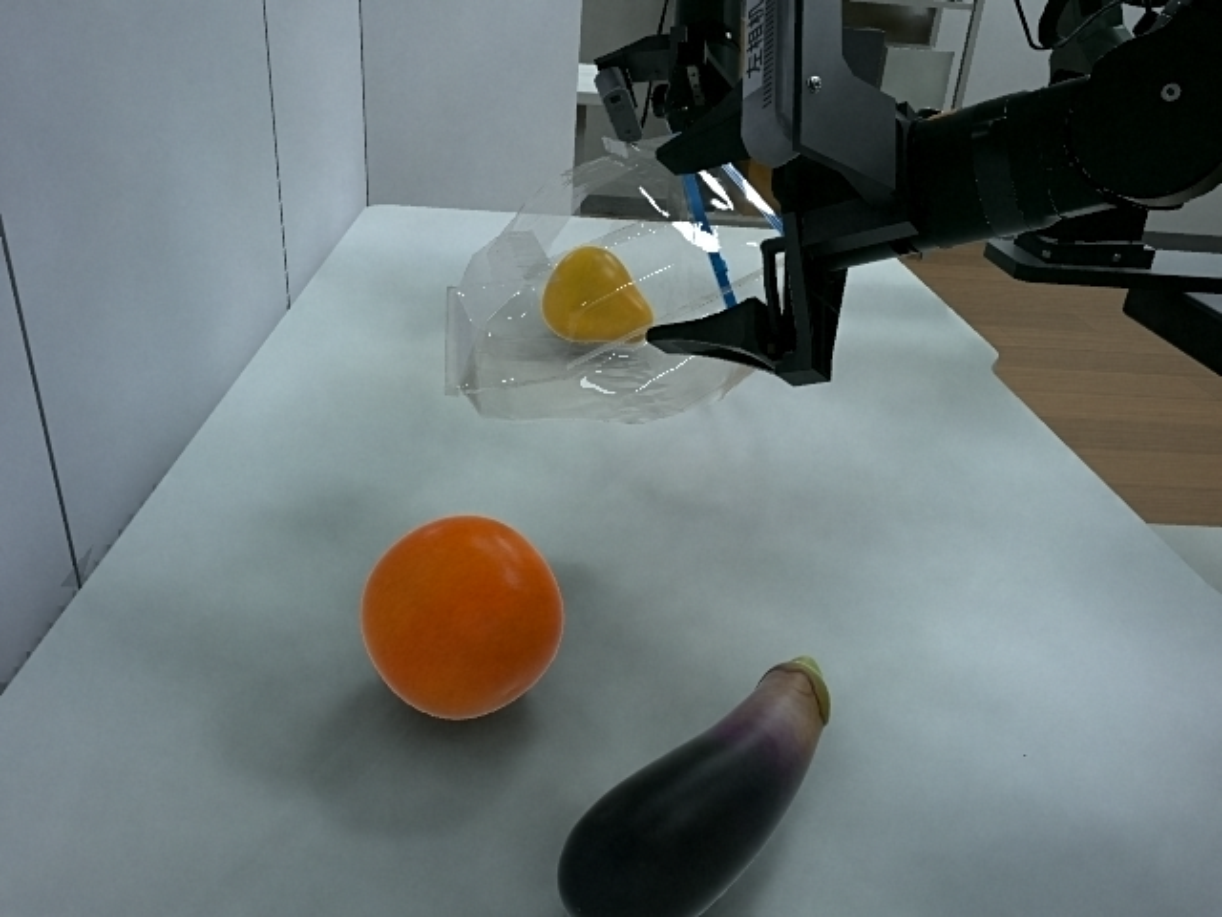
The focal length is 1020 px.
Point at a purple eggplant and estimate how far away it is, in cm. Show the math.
Position in the image: (703, 799)
Edges: (665, 752), (750, 865)
Size in the image = √((750 - 665)² + (865 - 752)²) = 141 px
Real size ≈ 4.4 cm
Depth = focal length · real size / size in the image = 1020 · 4.4 / 141 = 31.8 cm
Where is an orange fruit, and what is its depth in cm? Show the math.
Position in the image: (472, 650)
Edges: (390, 687), (532, 545)
Size in the image = √((532 - 390)² + (687 - 545)²) = 201 px
Real size ≈ 7.5 cm
Depth = focal length · real size / size in the image = 1020 · 7.5 / 201 = 38.1 cm
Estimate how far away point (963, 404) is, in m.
0.755
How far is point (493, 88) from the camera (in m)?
1.327
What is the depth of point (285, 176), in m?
0.821
